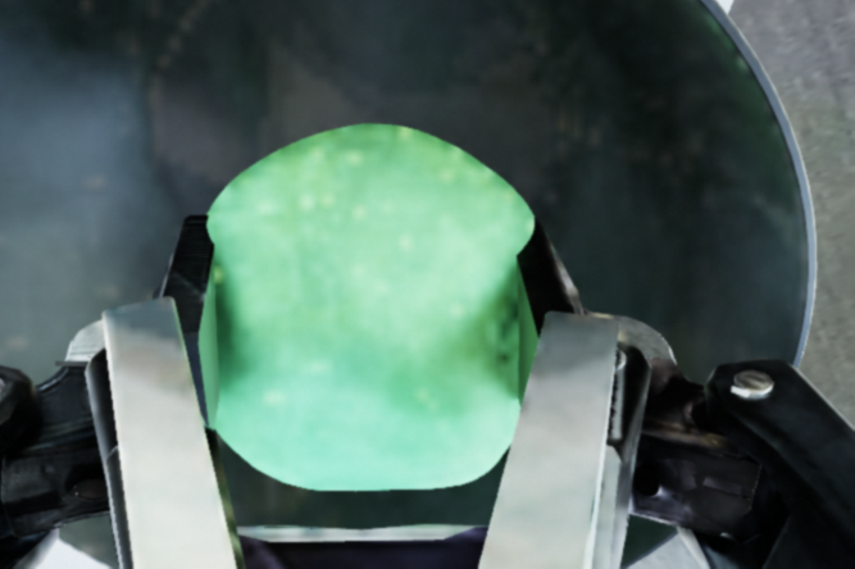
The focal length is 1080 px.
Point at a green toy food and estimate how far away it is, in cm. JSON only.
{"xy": [356, 256], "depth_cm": 16.1}
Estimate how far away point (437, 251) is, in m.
0.163
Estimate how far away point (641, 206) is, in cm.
22.5
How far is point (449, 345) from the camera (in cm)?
16.4
